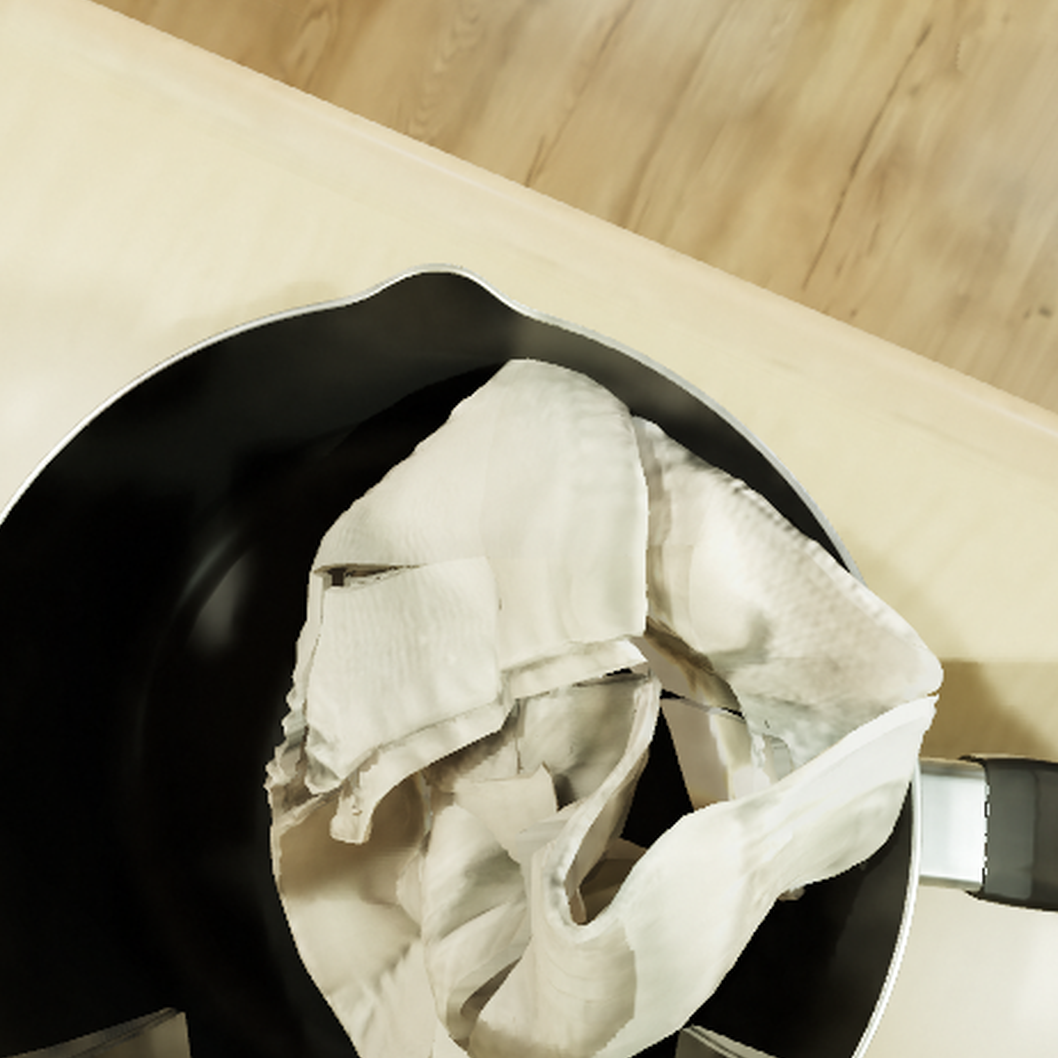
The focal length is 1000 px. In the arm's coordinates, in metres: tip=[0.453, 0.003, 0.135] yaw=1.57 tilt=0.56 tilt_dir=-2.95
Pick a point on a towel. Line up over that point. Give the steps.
Towel: at (578, 514)
Going straight down, the gripper lands at: (468, 943)
Gap right in the picture ≈ 0.021 m
Gap up in the picture ≈ 0.089 m
Picture right, in the arm's axes = (cos(yaw), sin(yaw)) = (cos(1.57), sin(1.57)) = (0.001, 1.000)
Picture up, in the arm's axes = (-sin(yaw), cos(yaw)) = (-1.000, 0.001)
Move = gap right · picture right + gap up · picture up = 0.021 · (0.001, 1.000) + 0.089 · (-1.000, 0.001) = (-0.089, 0.021) m
Target = tip + move = (0.453, 0.003) + (-0.089, 0.021) = (0.364, 0.024) m
Distance to move = √((-0.089)² + 0.021²) = 0.091 m
Lined up before moving (within 0.02 m)? 0.091 ≥ 0.02, so no
